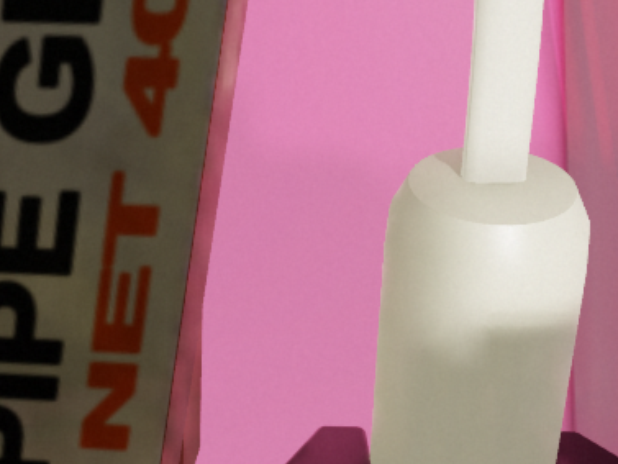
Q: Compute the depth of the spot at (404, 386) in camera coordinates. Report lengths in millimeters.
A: 89 millimeters.
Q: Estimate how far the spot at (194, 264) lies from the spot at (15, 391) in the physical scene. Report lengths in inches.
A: 1 inch.
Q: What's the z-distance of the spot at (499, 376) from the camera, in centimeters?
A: 9 centimeters.
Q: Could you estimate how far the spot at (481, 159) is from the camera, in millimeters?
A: 84 millimeters.
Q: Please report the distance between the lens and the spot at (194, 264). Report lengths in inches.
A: 5 inches.
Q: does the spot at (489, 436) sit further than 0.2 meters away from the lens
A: No.
